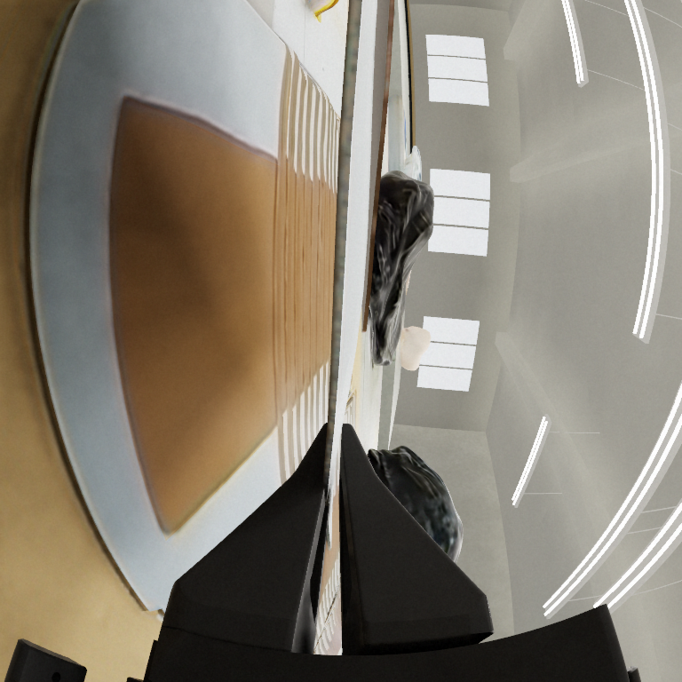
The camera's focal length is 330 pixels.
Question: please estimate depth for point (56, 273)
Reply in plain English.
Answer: Its depth is about 7.9 cm.

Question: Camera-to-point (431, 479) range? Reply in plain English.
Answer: Close to 85.4 cm.

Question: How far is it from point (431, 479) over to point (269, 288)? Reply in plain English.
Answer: It comes to 81.2 cm.

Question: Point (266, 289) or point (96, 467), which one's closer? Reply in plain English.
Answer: Point (96, 467) is closest.

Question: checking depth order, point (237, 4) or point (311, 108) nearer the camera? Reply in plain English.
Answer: Point (237, 4), by the look of it.

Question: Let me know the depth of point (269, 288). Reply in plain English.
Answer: Its depth is about 23.1 cm.

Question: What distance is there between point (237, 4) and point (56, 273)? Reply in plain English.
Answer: Close to 19.4 cm.

